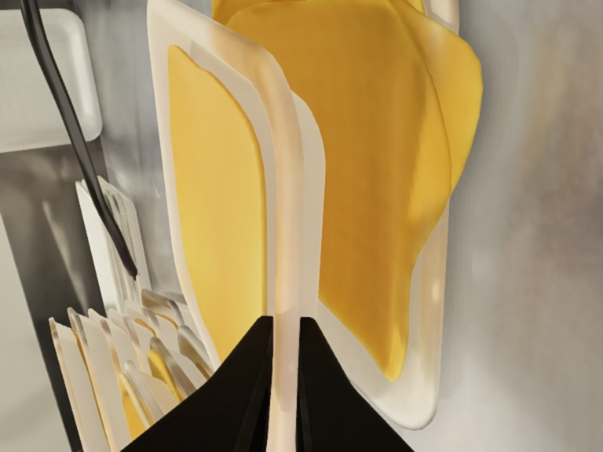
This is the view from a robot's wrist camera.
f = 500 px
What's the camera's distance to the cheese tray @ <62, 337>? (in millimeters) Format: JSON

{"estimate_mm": 329}

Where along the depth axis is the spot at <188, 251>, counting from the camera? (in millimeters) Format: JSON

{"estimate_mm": 209}

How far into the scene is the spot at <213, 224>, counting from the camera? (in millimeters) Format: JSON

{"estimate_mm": 173}

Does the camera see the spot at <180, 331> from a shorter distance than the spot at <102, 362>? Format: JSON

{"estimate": true}

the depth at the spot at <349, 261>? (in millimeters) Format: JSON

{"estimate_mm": 169}

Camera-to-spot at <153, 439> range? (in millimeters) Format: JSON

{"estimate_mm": 62}

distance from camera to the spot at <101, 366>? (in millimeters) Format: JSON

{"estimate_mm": 324}

